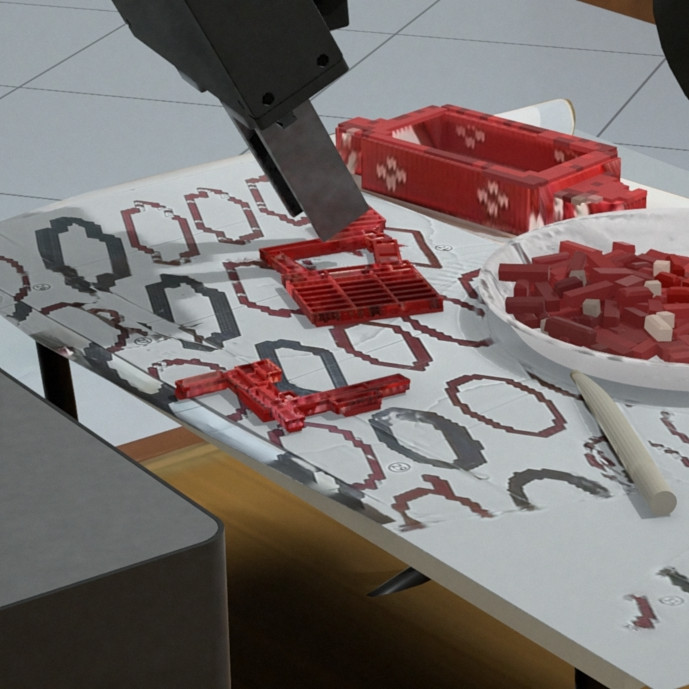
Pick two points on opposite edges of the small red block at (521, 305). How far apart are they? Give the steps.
Actual span ≈ 1.6 cm
Opposite edges: (505, 305), (544, 305)
Apparent span = 544 − 505 = 39 px
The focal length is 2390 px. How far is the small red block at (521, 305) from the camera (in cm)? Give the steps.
Depth = focal length × actual span ÷ apparent span = 2390 × 1.6 ÷ 39 = 98.1 cm
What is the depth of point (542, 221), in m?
1.070
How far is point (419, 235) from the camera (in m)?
1.081
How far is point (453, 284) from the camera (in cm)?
102.5
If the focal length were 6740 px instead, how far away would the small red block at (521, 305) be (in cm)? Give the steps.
Depth = focal length × actual span ÷ apparent span = 6740 × 1.6 ÷ 39 = 276.5 cm
